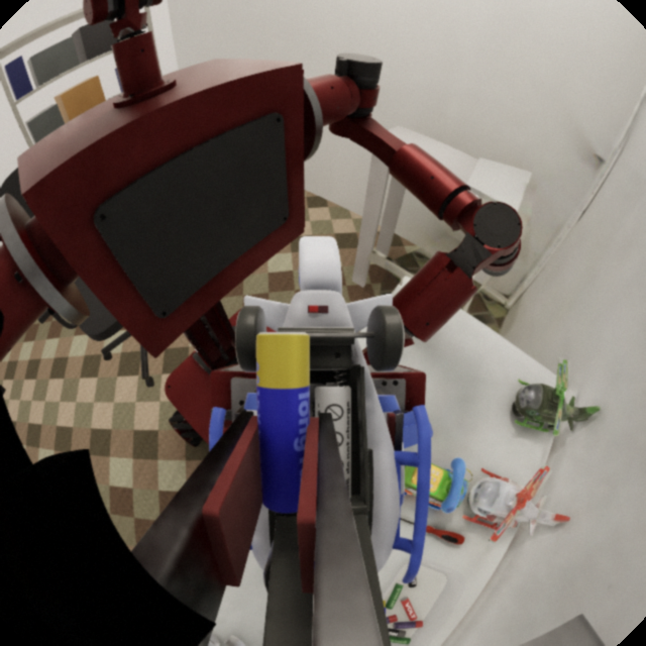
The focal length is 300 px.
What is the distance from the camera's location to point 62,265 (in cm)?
21.5

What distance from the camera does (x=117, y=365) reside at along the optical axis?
4.646 feet

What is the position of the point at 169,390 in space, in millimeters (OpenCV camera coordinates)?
(-589, 257, 1029)

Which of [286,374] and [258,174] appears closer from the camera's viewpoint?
[286,374]

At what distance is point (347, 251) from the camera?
1.876 metres

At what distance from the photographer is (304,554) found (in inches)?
1.60

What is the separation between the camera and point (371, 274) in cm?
178.7

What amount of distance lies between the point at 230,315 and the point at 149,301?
1.354 metres

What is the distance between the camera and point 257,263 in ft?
1.405

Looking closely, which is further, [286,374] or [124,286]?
[124,286]

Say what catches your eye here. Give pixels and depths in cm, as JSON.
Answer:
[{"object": "blue toy handset", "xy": [454, 500], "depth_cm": 35.4}, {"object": "clear plastic battery box", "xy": [443, 584], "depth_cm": 34.1}, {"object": "green toy helicopter", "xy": [535, 404], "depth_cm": 43.7}, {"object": "blue battery", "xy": [281, 422], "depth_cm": 7.0}]

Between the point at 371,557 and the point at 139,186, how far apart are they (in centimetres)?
28.9

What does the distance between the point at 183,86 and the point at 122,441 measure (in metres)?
1.568

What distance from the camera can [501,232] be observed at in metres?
0.306

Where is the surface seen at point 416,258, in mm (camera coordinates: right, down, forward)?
(609, -418, 1870)

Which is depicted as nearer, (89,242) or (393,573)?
(89,242)

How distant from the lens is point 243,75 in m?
0.217

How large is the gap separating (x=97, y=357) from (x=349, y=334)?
6.245ft
